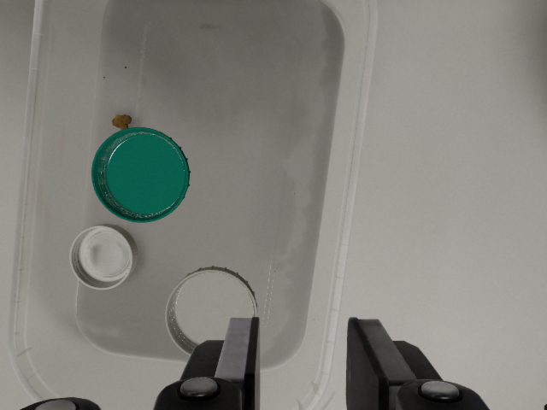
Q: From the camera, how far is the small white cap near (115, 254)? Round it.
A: About 0.23 meters from the camera.
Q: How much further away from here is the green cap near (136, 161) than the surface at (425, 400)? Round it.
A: Just about 0.16 meters.
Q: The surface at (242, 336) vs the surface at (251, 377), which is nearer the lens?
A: Closer: the surface at (251, 377)
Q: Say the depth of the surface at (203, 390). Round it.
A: The surface at (203, 390) sits about 0.07 meters away.
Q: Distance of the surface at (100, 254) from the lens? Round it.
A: 0.23 meters, roughly.
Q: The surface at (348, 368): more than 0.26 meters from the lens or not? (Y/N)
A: N
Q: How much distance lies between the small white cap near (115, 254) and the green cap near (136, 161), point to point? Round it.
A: 0.04 meters
